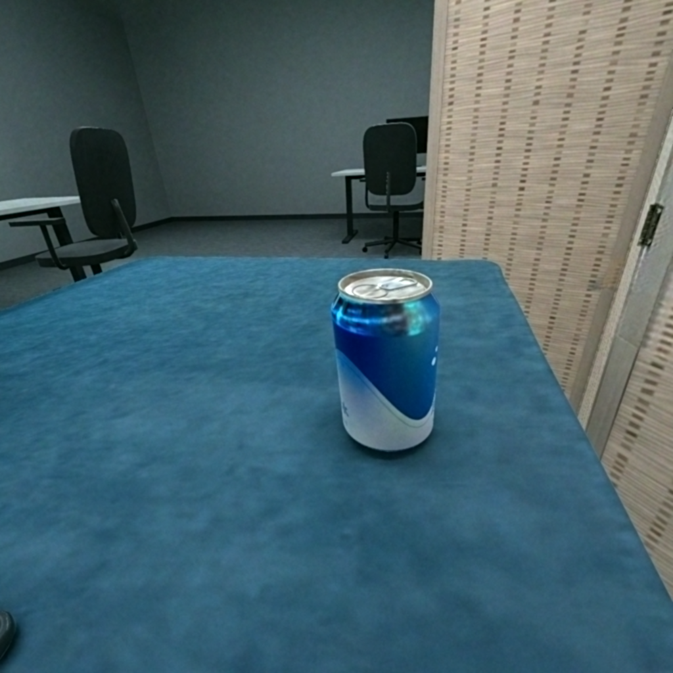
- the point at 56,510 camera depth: 22 centimetres
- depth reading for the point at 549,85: 80 centimetres
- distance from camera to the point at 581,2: 72 centimetres
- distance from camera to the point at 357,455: 24 centimetres
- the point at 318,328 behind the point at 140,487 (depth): 19 centimetres
